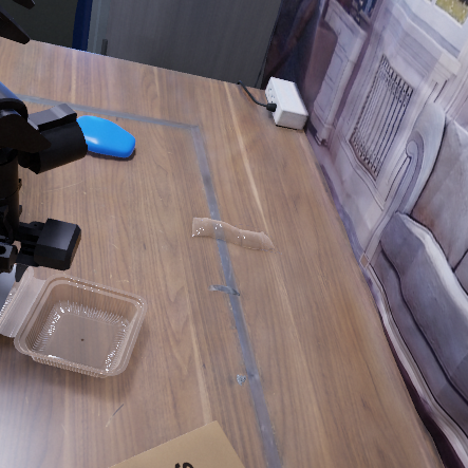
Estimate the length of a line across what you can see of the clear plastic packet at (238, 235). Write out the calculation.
Actual size ≈ 14.9 cm
Edge pixels: (192, 226), (273, 242)
Size in pixels = √((273 - 192)² + (242 - 226)²) = 83 px
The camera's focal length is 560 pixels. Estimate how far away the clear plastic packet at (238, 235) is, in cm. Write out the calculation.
Depth = focal length × actual size / size in pixels = 560 × 14.9 / 83 = 100.5 cm
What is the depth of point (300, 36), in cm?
139.9
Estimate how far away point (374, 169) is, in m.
1.056
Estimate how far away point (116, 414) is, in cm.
71.7
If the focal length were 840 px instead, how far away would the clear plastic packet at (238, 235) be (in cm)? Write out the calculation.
Depth = focal length × actual size / size in pixels = 840 × 14.9 / 83 = 150.8 cm
